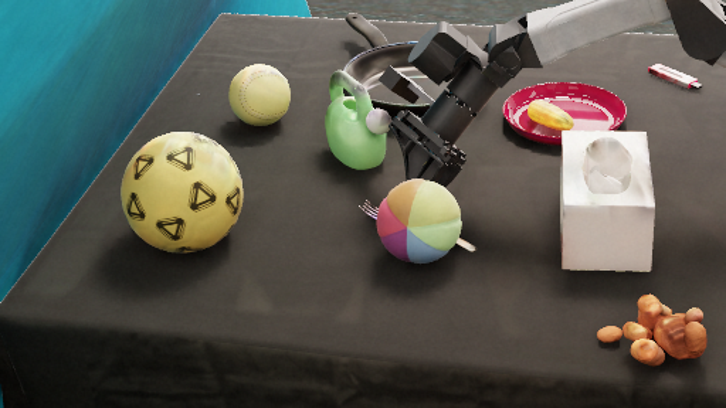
### The multicolored ball @ (421,213) further away than the yellow toy corn cob @ (549,118)?
No

### Would you say the green watering can @ (360,121) sits under 5 meters away from the camera?
Yes

### Work out how far the white tissue box @ (624,234) is from the camera's viewpoint. Answer in metres. Leave out the unit.
1.91

### How far off is the surface at (702,390) from whoever took this picture? Answer in metres. Leave out the unit.
1.72

### The surface at (292,211) or the surface at (240,64), farther from camera?
surface at (240,64)

